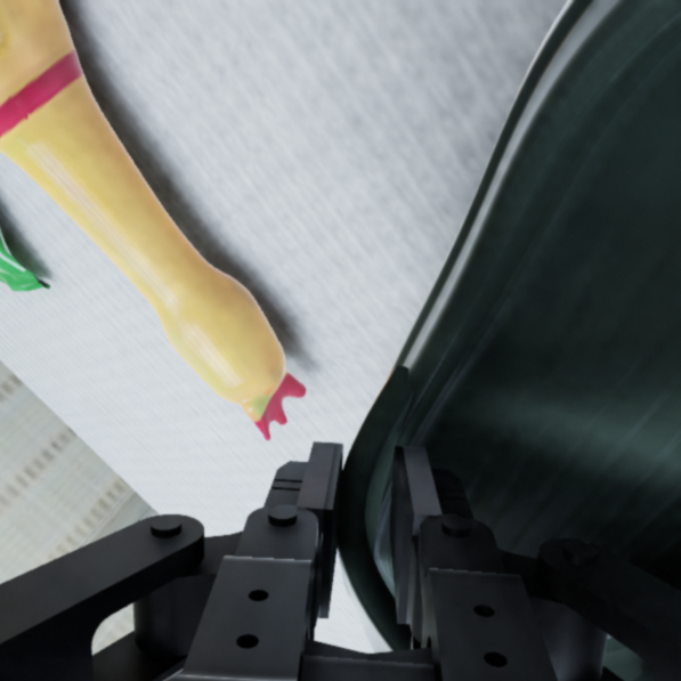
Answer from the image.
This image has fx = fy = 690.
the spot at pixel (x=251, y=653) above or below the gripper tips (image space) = below
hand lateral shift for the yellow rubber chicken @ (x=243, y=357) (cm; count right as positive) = -4.5
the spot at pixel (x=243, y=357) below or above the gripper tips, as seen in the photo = above
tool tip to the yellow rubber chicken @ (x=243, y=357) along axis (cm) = 9.7
